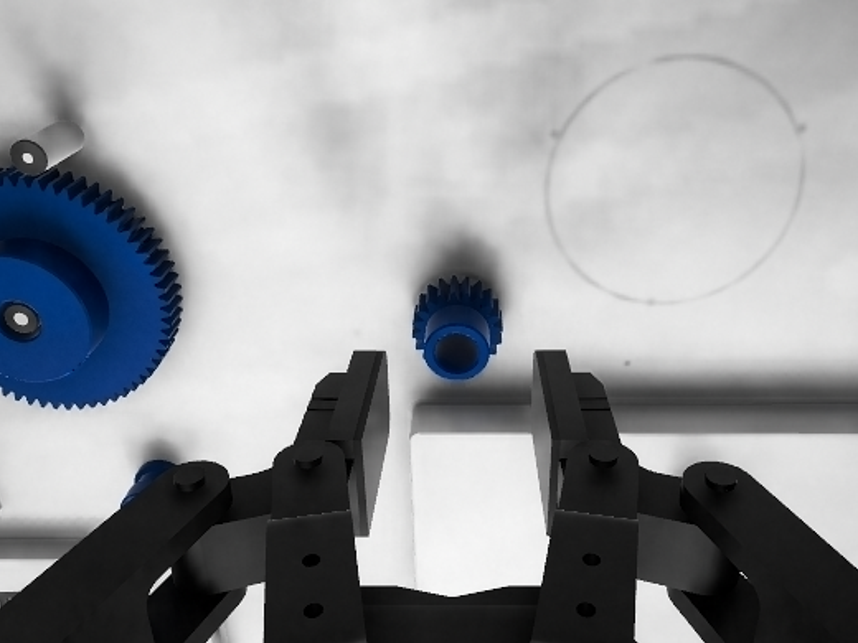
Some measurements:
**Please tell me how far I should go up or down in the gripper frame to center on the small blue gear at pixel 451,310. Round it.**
up: 0.01 m

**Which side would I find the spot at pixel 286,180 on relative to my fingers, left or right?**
left

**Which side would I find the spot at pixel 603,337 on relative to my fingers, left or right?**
right

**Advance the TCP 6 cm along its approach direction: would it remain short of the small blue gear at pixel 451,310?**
no

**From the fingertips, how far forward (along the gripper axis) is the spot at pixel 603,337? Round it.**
0.04 m

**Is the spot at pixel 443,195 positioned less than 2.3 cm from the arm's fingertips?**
no

